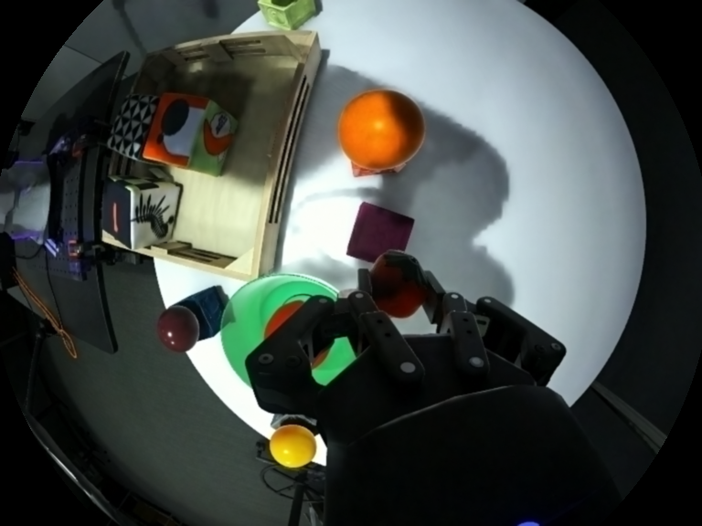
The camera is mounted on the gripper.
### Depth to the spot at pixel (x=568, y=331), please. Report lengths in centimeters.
31.6 centimeters

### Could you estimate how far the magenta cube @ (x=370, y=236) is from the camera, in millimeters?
240 millimeters

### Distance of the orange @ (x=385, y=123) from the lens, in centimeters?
15.3 centimeters

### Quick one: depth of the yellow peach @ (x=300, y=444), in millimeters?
239 millimeters

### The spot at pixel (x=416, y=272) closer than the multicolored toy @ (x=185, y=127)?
yes

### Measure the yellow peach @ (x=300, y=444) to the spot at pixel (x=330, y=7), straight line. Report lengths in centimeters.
60.0 centimeters

